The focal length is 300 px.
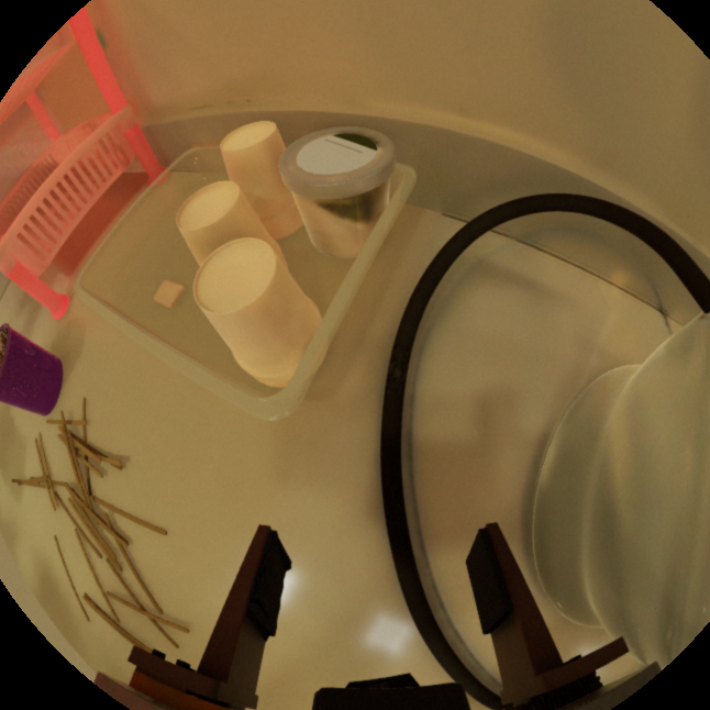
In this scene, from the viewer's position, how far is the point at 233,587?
0.070m

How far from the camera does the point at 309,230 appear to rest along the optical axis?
0.797 feet

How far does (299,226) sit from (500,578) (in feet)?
1.015

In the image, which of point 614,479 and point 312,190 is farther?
point 312,190

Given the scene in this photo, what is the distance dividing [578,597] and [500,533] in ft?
0.457

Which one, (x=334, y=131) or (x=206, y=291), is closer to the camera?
(x=206, y=291)

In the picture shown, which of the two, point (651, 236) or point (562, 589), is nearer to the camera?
point (651, 236)

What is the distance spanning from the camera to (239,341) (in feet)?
0.538

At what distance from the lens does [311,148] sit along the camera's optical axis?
7.78 inches

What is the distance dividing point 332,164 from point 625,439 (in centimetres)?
24.8

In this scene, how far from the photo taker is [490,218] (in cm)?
19.1

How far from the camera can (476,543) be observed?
91 millimetres

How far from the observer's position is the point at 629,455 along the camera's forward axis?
95 millimetres

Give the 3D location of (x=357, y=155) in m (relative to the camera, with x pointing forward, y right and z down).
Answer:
(0.188, 0.000, -0.145)

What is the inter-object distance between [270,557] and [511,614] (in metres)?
0.080

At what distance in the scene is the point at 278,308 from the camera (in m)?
0.158

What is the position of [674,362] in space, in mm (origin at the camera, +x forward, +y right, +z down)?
(87, 151, 6)
